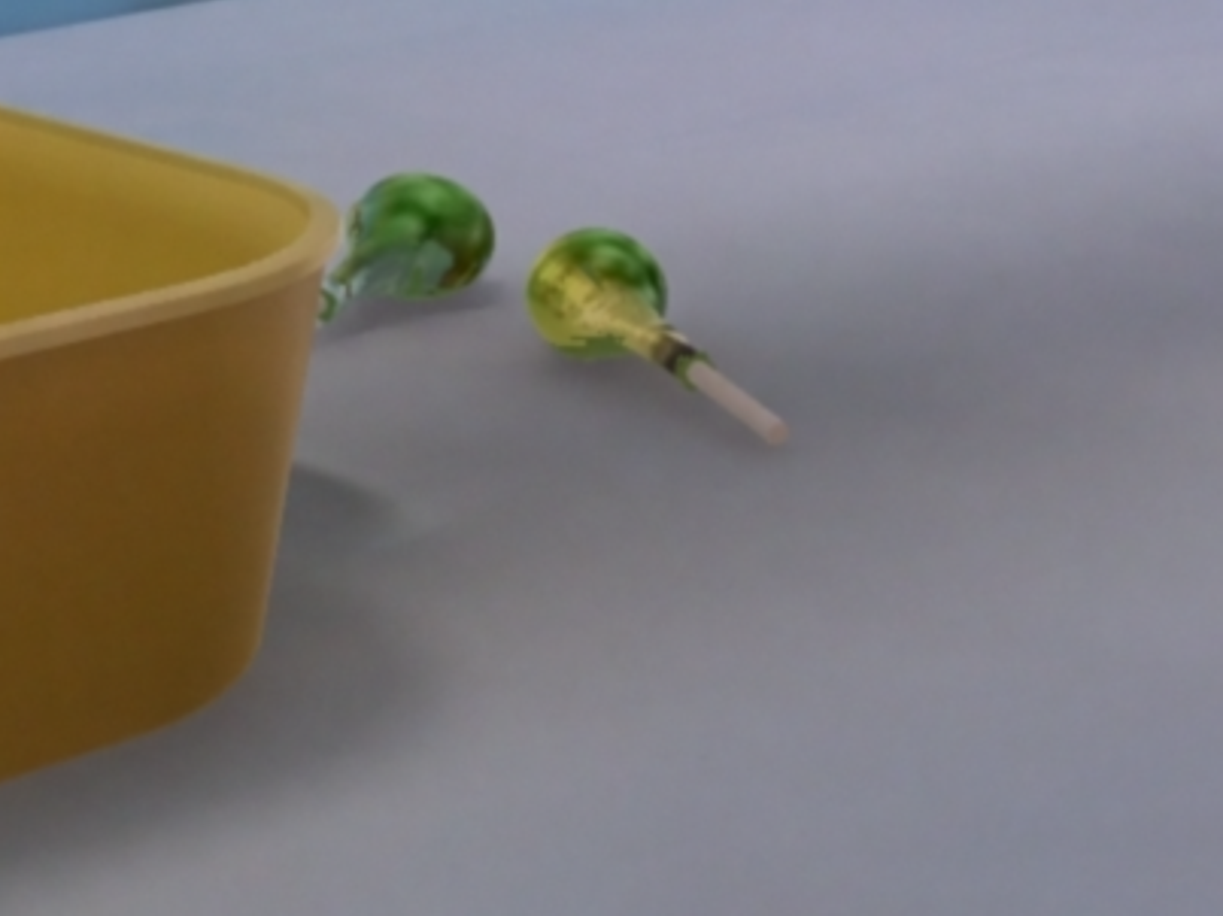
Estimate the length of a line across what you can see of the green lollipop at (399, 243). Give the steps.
True span ≈ 2.6 cm
Endpoints: (385, 178), (411, 299)
Span in pixels = √((411 − 385)² + (299 − 178)²) = 124 px
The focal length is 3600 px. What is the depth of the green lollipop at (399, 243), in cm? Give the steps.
Distance = focal length × true span ÷ span in pixels = 3600 × 2.6 ÷ 124 = 75.5 cm
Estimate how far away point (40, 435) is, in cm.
46.6
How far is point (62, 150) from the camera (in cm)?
57.3
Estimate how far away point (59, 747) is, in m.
0.49
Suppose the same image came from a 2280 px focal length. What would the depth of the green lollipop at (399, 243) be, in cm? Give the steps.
Distance = focal length × true span ÷ span in pixels = 2280 × 2.6 ÷ 124 = 47.8 cm
